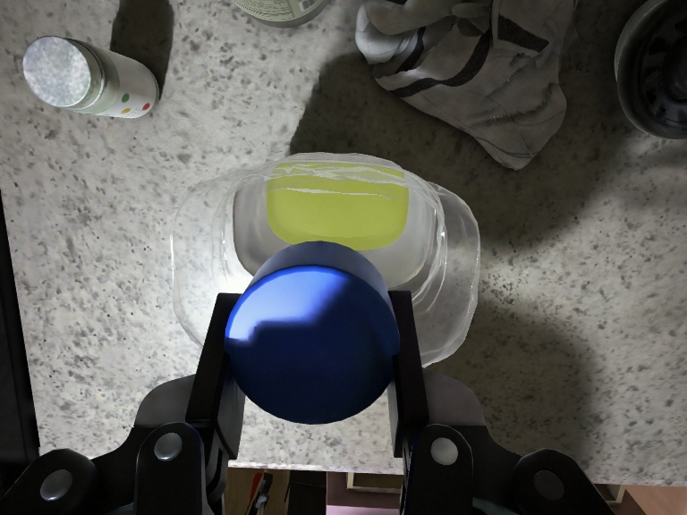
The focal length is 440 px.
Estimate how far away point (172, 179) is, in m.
0.39
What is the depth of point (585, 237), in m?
0.41
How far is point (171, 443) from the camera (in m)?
0.09
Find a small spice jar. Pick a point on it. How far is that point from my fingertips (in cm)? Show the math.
Where the fingertips would meet: pixel (317, 308), depth ≈ 12.7 cm
Small spice jar: pixel (138, 99), depth ≈ 33.0 cm
Forward = object depth − fingertip depth = 33.0 − 12.7 = 20.3 cm
Right of the fingertips ≈ -14.7 cm
Down from the fingertips ≈ -13.3 cm
Straight-line distance = √(forward² + right² + down²) = √(20.3² + (-14.7)² + (-13.3)²) = 28.4 cm
